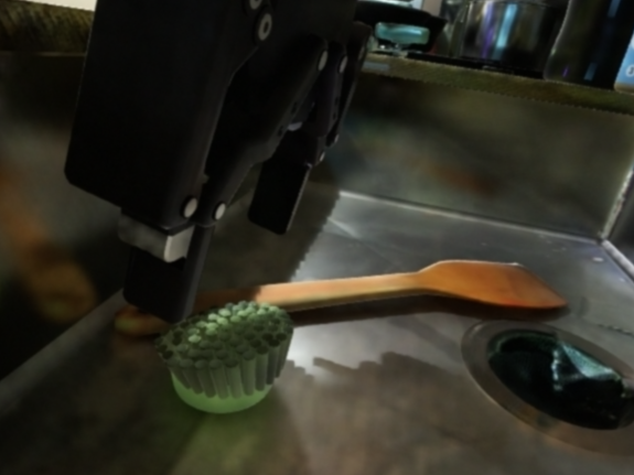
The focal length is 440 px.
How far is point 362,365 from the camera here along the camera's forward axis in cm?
24.8

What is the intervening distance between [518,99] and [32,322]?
0.451m

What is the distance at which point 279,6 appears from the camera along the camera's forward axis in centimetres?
11.2

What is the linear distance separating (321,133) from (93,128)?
107mm

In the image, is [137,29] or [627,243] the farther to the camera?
[627,243]

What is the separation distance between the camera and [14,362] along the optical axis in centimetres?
19.8

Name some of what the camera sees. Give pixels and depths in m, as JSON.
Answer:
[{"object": "wooden spatula", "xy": [483, 276], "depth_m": 0.347}, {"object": "green scrub brush", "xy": [205, 357], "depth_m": 0.186}, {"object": "steel pot", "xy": [509, 22], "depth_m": 0.931}]

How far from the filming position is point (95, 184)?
0.326ft

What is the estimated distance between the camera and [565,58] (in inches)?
21.61

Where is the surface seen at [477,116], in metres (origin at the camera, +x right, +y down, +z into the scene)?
(0.170, -0.127, 0.461)

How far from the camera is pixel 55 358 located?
21.7 centimetres

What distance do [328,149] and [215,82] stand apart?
1.396 feet

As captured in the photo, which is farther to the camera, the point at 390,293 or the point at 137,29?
the point at 390,293

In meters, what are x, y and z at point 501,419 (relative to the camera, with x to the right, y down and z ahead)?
(0.096, 0.095, 0.225)

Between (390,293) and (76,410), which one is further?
(390,293)

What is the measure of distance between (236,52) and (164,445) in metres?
0.160

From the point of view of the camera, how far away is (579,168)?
456 millimetres

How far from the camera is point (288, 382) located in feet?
0.743
